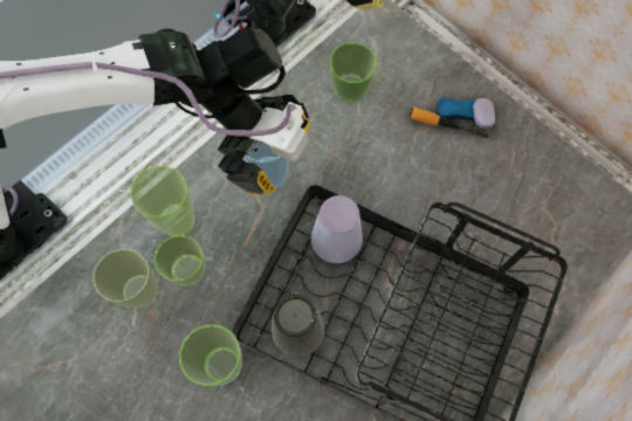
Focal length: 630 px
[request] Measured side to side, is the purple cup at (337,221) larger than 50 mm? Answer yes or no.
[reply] Yes.
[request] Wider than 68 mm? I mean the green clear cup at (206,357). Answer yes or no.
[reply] Yes.
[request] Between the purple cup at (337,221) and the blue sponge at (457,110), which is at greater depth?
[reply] The blue sponge.
